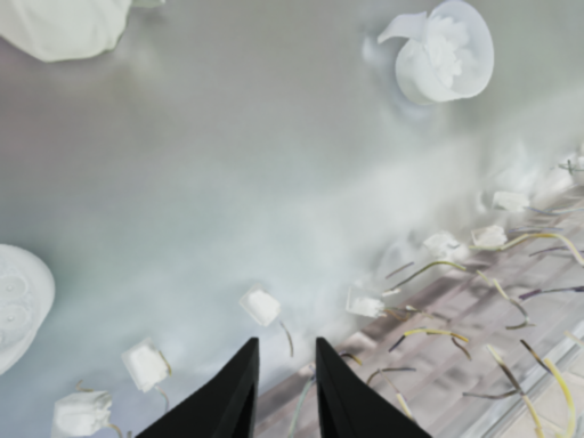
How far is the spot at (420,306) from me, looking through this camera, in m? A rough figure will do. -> It's 0.32 meters away.
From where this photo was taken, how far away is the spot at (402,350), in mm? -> It's about 265 millimeters away.
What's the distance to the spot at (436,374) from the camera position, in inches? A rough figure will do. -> 9 inches.
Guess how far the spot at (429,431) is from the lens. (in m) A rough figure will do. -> The spot at (429,431) sits about 0.20 meters away.
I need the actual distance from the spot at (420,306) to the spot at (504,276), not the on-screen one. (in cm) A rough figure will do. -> Just about 10 centimeters.
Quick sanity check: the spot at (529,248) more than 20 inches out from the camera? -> No.
